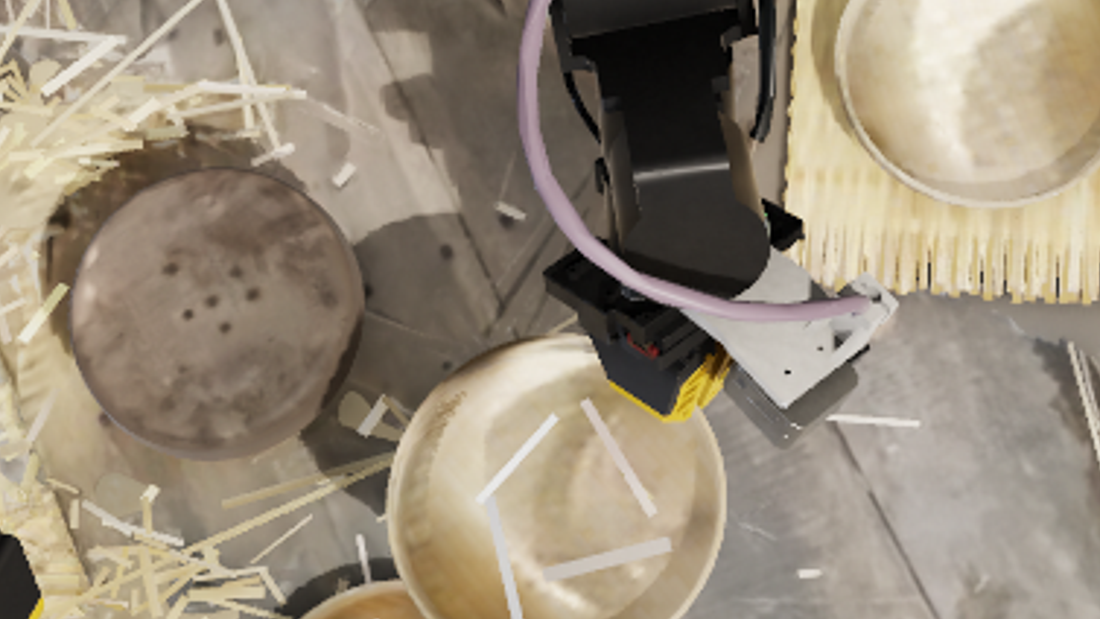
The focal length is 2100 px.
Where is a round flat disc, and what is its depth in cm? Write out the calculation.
Pixel: (196, 273)
Endpoints: (217, 166), (217, 461)
Size in pixels = 461 - 166 = 295 px
True size ≈ 15.5 cm
Depth = focal length × true size / size in pixels = 2100 × 15.5 / 295 = 110.3 cm
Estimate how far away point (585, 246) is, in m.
0.760
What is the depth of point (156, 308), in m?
1.095
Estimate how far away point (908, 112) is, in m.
1.143
